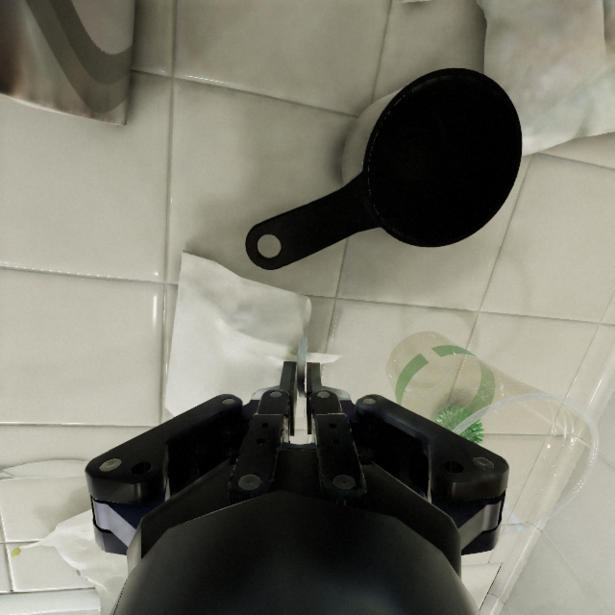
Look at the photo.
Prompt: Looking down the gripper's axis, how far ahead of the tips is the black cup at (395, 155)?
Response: The black cup at (395, 155): 54 millimetres.

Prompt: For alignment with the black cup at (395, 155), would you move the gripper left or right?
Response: Confirmed: right.

